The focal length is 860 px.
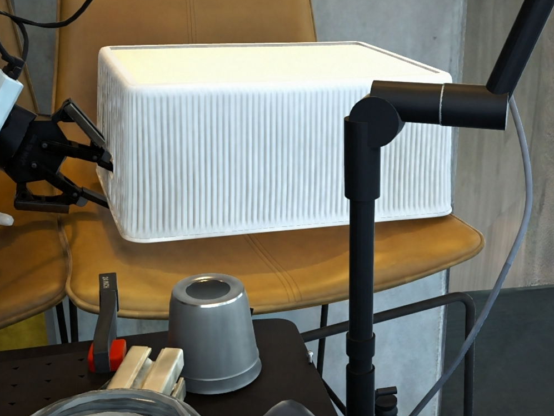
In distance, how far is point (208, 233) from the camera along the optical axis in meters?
0.899

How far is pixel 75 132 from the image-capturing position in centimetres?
117.4

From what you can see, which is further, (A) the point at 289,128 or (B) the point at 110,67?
(B) the point at 110,67

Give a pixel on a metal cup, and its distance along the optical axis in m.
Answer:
(218, 299), 0.648 m

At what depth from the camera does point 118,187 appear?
915 millimetres

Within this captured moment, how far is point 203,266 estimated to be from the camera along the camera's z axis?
3.053ft

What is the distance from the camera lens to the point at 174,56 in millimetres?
1023

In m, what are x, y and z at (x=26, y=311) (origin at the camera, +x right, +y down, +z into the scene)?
(-0.242, 0.100, 0.833)

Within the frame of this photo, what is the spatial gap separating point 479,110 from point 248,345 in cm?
26.2

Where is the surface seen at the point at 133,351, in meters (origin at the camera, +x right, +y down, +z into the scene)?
(-0.104, 0.103, 0.621)

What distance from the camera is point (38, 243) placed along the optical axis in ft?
3.052

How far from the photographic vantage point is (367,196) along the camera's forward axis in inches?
22.11

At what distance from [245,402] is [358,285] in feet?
0.444

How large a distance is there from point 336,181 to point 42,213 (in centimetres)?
36.1

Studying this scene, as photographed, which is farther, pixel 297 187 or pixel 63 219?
pixel 63 219

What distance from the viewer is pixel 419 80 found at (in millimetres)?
926

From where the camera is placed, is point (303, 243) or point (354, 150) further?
point (303, 243)

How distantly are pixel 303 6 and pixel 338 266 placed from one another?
488 millimetres
